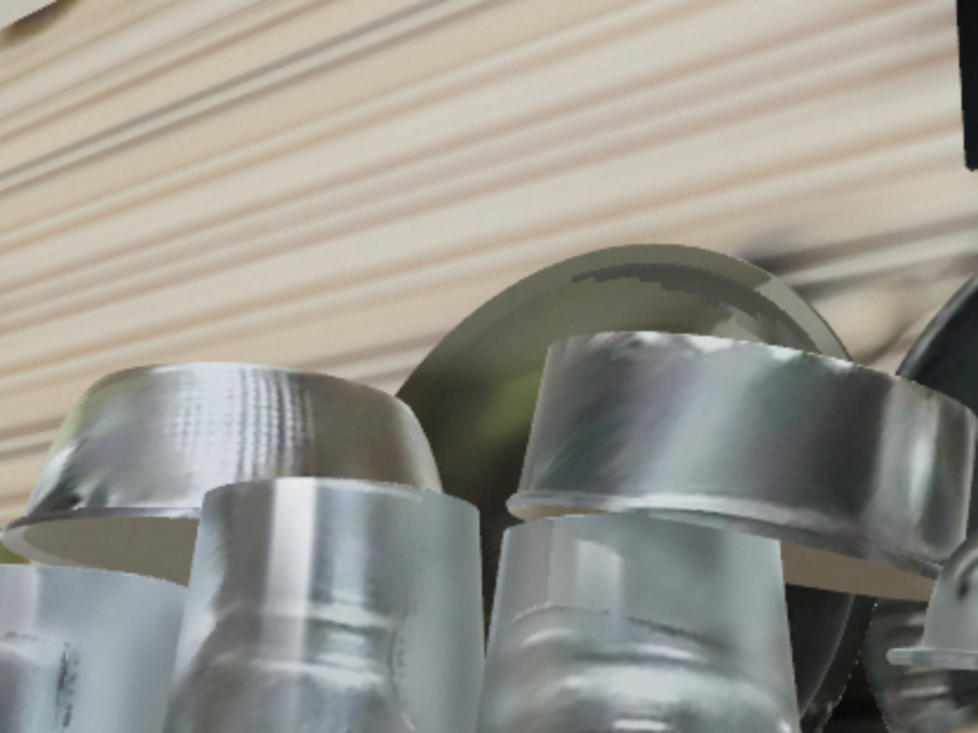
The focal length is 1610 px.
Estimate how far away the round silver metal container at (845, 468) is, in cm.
48.6
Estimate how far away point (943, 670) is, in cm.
60.1
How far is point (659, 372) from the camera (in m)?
0.472
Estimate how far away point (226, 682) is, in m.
0.556
